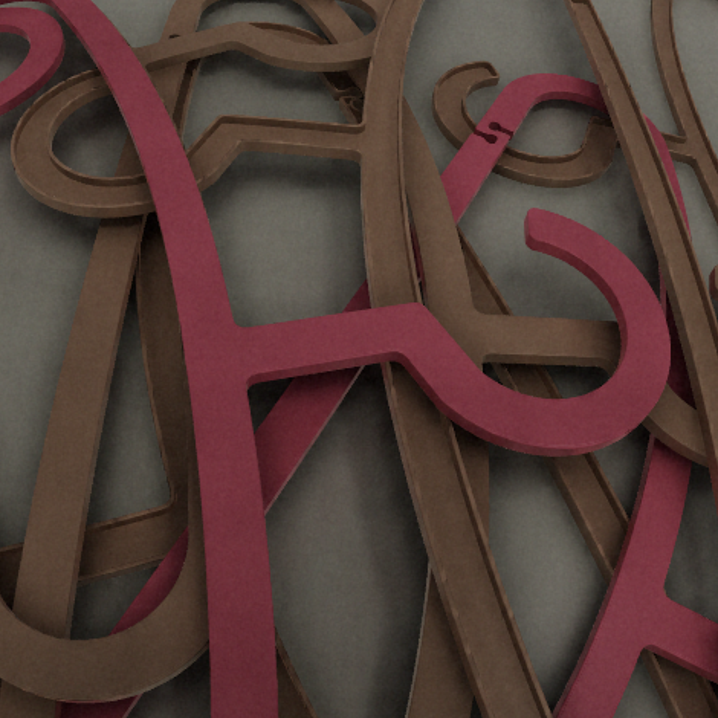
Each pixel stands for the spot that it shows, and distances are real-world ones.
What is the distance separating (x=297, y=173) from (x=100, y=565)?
5.90 inches

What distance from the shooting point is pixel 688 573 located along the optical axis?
0.18 meters

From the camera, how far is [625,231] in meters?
0.25

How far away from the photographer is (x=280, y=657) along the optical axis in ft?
0.51

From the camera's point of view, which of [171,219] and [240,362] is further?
[171,219]

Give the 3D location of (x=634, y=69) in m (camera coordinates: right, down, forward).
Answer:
(0.141, -0.145, 0.324)

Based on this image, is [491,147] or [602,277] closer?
[602,277]

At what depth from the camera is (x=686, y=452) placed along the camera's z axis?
7.23 inches

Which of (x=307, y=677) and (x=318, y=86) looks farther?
(x=318, y=86)

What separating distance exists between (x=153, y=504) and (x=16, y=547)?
3.7 cm

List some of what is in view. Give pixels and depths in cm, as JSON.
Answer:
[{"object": "beige hanger", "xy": [428, 471], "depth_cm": 16.7}]

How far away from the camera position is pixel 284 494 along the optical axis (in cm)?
18.0

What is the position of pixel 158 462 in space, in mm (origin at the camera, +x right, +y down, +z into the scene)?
(-52, 27, 180)

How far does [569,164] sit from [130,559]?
21.4 cm

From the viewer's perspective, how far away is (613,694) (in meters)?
0.15

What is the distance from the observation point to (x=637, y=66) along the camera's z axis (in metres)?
0.33

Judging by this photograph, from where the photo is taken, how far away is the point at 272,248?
0.23 metres

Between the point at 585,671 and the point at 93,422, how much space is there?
0.14 meters
